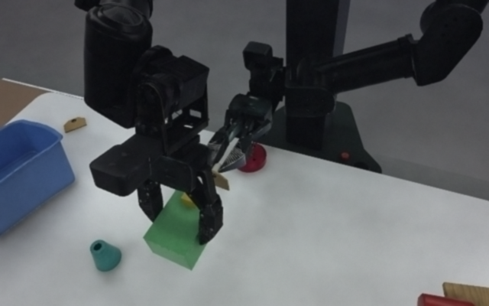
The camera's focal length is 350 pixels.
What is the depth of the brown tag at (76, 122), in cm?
85.9
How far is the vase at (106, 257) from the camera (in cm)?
66.6
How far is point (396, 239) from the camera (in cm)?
63.1
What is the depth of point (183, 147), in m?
0.445
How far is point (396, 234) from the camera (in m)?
0.638
